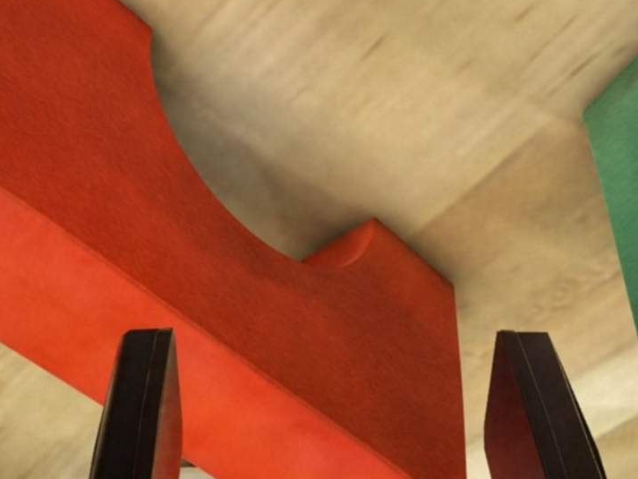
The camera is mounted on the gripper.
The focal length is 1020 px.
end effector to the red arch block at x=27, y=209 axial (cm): 4.4
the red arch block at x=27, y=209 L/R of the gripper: left
